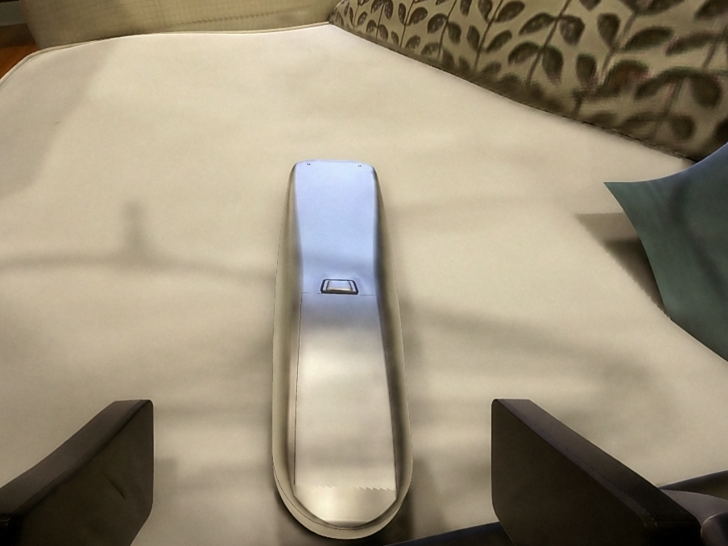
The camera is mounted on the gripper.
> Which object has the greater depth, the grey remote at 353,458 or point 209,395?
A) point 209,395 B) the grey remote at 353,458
A
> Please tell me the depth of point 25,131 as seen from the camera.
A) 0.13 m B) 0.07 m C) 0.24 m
C
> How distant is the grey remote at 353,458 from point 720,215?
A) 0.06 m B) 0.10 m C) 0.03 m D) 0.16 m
D
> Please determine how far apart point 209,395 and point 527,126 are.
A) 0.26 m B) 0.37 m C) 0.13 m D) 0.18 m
A
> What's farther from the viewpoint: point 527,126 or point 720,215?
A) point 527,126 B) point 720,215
A
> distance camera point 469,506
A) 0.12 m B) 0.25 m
A
